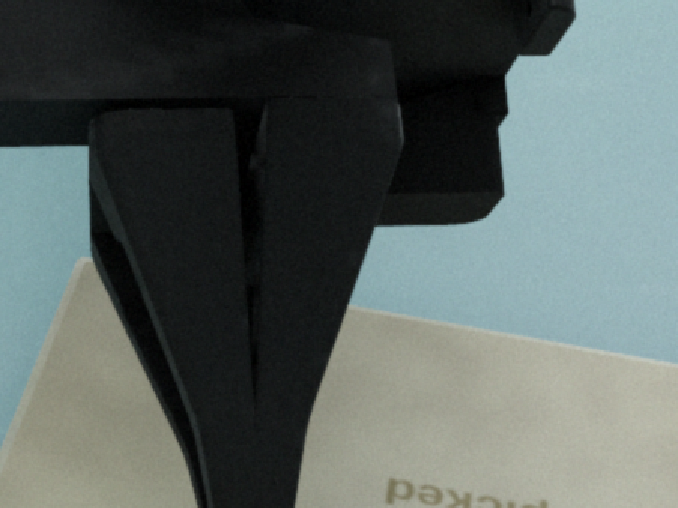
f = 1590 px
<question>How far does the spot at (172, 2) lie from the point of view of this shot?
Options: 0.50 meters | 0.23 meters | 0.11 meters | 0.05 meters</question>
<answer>0.23 meters</answer>
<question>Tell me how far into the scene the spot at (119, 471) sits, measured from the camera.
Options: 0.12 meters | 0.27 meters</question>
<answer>0.27 meters</answer>
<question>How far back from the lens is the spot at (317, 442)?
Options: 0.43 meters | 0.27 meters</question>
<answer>0.27 meters</answer>
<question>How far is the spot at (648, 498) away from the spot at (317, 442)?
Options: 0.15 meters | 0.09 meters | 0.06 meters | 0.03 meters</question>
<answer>0.06 meters</answer>
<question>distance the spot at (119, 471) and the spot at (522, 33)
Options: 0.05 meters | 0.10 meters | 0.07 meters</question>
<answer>0.10 meters</answer>
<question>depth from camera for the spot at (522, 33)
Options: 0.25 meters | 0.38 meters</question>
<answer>0.25 meters</answer>
